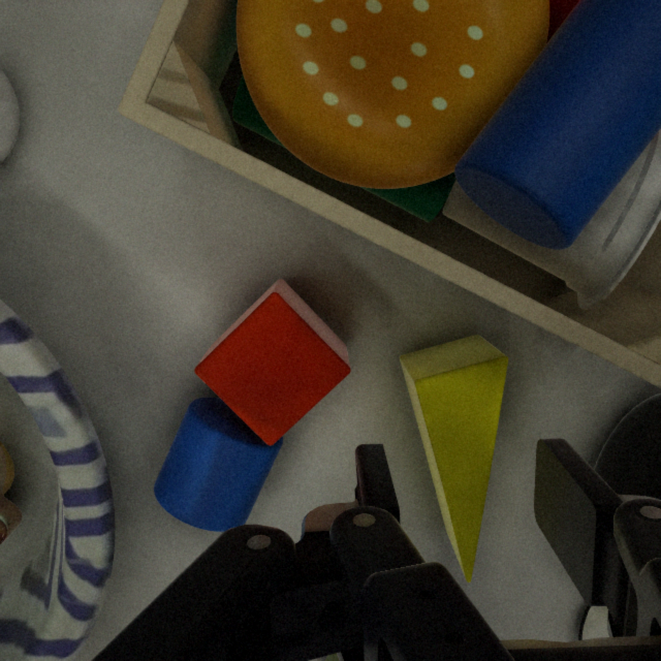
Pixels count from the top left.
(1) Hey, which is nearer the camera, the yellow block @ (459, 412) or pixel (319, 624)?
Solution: pixel (319, 624)
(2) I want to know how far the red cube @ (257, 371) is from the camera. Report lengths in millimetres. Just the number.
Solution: 170
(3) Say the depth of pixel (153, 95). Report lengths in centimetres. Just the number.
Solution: 12.6
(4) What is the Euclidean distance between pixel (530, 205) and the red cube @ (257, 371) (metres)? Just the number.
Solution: 0.080
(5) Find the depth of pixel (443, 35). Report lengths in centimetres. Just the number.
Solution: 13.2
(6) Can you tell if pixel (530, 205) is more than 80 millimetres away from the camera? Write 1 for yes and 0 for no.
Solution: 1
